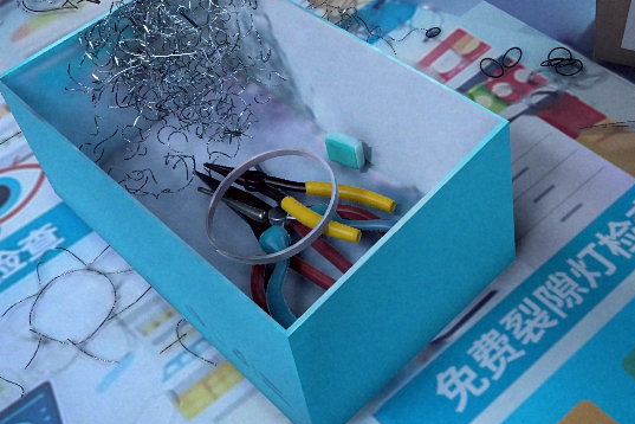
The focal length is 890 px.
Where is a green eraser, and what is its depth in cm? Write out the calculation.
Location: (347, 149)
Edge pixels: (325, 143), (364, 156)
Apparent size = √((364 − 325)² + (156 − 143)²) = 41 px
True size ≈ 2.7 cm
Distance = focal length × true size ÷ apparent size = 890 × 2.7 ÷ 41 = 58.6 cm
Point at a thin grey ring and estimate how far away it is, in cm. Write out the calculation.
Location: (328, 219)
Edge pixels: (223, 255), (321, 157)
Apparent size = √((321 − 223)² + (255 − 157)²) = 139 px
True size ≈ 8.5 cm
Distance = focal length × true size ÷ apparent size = 890 × 8.5 ÷ 139 = 54.4 cm
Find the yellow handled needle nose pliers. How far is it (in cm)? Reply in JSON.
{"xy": [291, 205], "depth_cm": 54.0}
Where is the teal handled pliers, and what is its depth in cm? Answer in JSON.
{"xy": [271, 241], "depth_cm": 52.6}
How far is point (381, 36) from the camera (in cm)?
68.2
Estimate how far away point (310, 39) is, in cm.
56.1
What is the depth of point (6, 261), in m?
0.58
